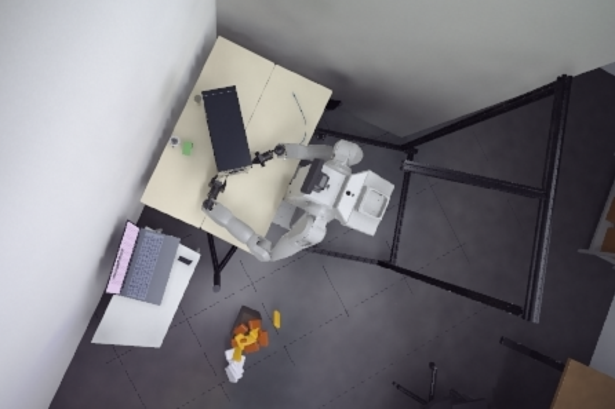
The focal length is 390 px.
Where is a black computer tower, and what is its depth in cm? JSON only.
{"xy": [233, 142], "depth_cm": 208.3}
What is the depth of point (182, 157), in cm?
246.3
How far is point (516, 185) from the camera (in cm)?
160.2
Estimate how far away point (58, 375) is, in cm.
286.4
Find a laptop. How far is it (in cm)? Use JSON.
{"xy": [137, 247], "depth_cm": 256.0}
